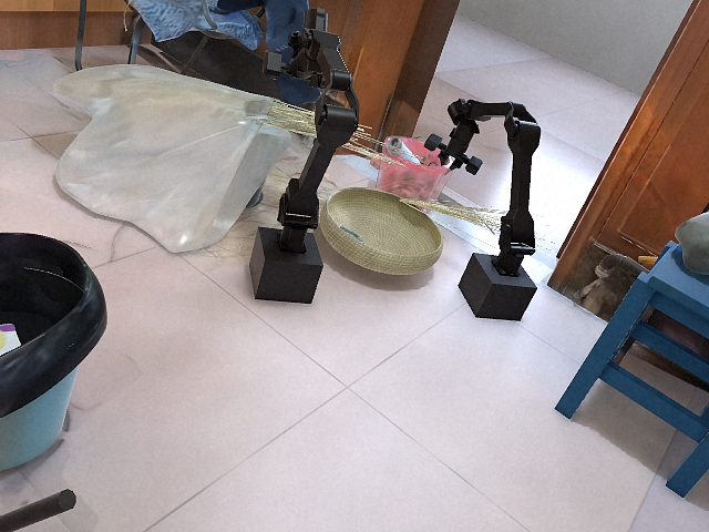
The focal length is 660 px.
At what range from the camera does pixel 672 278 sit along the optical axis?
4.359ft

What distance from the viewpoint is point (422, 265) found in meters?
1.737

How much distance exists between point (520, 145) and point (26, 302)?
121.2 centimetres

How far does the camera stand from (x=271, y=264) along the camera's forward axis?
150.8cm

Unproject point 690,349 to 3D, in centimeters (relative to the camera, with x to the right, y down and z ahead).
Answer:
(81.7, 20.3, 159.8)

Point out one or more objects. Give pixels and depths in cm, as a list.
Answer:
- translucent plastic bag [192, 133]: 166.8 cm
- round straw basket [402, 252]: 189.4 cm
- blue stool [672, 299]: 131.8 cm

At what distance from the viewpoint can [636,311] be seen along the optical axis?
135.9 centimetres

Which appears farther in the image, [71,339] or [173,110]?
[173,110]

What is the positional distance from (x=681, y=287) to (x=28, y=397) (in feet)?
3.859

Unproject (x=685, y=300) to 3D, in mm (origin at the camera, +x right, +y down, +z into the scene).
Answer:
(648, 68, 1289)

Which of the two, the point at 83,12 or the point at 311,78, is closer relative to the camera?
the point at 311,78

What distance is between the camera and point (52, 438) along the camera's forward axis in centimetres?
107.2

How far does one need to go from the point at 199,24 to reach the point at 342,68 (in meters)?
0.719

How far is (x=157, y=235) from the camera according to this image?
5.352 feet

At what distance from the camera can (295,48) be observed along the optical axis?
1599mm

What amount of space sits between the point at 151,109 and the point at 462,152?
3.026 feet

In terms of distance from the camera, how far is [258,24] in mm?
1980

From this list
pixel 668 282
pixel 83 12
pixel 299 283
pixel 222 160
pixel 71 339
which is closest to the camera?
pixel 71 339
